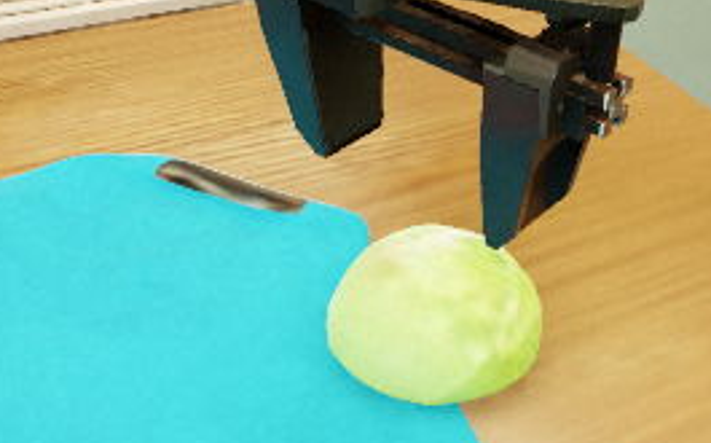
I need to know: is the point at (629, 221) over 200 mm from the camera? (Y/N)
Y

Distance of the point at (256, 44) from the lens?
Approximately 432 mm

Estimate the distance from the camera to the point at (645, 138).
Approximately 369 mm

Give me the direct distance from the point at (256, 44) to the light green cabbage near (414, 326).
Approximately 212 mm

